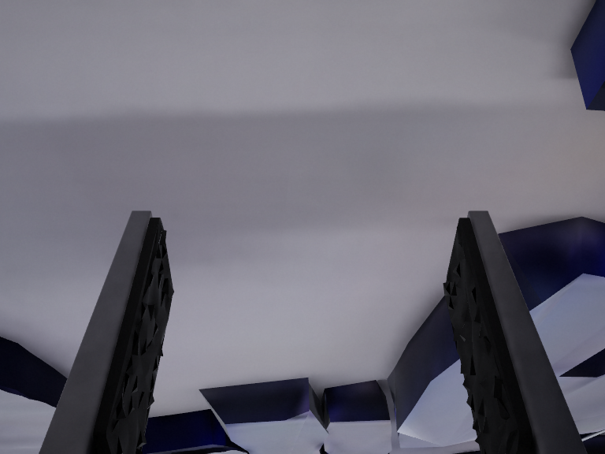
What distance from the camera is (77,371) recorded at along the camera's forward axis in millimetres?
109

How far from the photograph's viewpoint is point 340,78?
0.184 m

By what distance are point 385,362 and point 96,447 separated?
0.326 meters

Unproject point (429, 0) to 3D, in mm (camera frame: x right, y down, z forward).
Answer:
(30, -54, 162)

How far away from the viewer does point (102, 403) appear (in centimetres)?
10.5

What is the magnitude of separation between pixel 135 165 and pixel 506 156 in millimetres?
120

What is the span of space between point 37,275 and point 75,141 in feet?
0.312

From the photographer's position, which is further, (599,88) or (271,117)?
(271,117)

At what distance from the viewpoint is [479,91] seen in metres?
0.193

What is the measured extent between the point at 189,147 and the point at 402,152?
67mm

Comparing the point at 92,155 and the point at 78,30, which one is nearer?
the point at 78,30

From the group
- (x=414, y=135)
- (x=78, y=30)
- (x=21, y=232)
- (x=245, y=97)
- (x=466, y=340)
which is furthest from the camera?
(x=21, y=232)

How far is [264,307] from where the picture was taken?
1.057ft

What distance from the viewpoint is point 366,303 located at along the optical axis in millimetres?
329

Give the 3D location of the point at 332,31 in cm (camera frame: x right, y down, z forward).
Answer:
(0.7, -4.8, 16.8)

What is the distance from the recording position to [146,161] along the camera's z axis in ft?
0.688

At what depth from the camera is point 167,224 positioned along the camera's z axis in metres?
0.245
